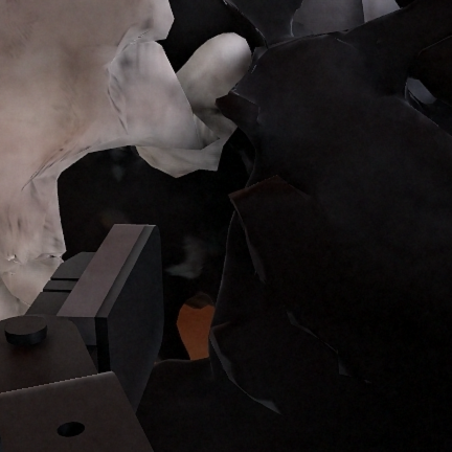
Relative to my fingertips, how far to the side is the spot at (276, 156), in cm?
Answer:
1.0 centimetres to the left
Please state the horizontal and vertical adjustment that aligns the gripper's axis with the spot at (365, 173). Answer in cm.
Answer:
0.5 centimetres to the right; 1.5 centimetres up
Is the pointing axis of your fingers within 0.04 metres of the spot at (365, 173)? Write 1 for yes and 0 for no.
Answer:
1
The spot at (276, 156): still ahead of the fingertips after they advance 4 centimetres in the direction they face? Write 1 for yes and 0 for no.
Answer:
0
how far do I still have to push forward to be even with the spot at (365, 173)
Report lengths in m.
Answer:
0.016 metres
